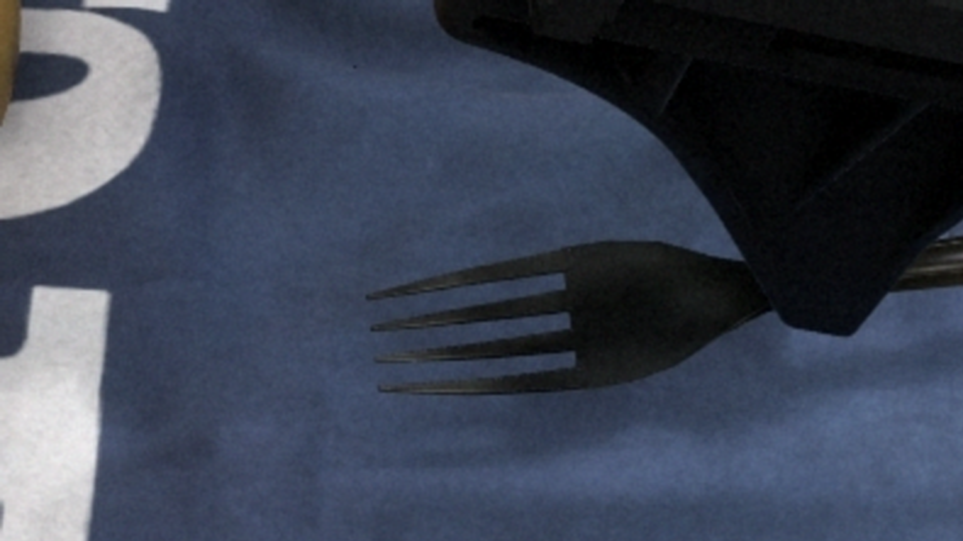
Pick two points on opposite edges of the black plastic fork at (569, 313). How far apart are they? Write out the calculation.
Actual size: about 2.3 cm
Edge pixels: (559, 248), (582, 389)
Size in pixels = sqrt((582 - 559)^2 + (389 - 248)^2) = 143 px
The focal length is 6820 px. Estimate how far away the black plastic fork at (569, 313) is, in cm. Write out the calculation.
Depth = focal length * actual size / size in pixels = 6820 * 2.3 / 143 = 109.7 cm
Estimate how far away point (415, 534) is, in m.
1.099
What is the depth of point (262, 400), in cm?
111.4
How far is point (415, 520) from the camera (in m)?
1.101
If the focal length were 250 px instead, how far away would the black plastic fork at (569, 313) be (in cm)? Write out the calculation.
Depth = focal length * actual size / size in pixels = 250 * 2.3 / 143 = 4.0 cm
